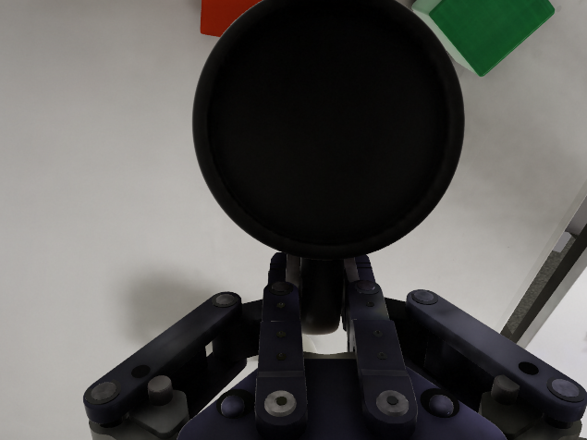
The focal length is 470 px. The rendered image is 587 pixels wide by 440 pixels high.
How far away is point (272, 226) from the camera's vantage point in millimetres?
158

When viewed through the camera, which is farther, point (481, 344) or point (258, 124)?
point (258, 124)

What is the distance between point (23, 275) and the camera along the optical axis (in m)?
0.403

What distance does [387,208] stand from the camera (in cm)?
15.9

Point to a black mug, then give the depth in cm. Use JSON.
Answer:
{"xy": [283, 119], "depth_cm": 15.6}

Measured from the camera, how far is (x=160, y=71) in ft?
1.053

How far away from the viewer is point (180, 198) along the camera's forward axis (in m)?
0.367

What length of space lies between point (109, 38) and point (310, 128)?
219 mm

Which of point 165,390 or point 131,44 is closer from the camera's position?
point 165,390

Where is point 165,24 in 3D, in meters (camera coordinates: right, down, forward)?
(-0.083, -0.127, 0.307)

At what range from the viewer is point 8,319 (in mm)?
427

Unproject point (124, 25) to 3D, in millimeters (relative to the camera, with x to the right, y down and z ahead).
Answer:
(-110, -127, 307)

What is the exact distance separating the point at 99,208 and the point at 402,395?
32.2 centimetres

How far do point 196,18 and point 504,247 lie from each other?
11.51 inches

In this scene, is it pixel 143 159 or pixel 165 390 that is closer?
pixel 165 390

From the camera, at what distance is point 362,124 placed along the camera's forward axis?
157 mm

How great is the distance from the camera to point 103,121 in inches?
13.31

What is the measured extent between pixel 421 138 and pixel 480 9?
0.469 feet
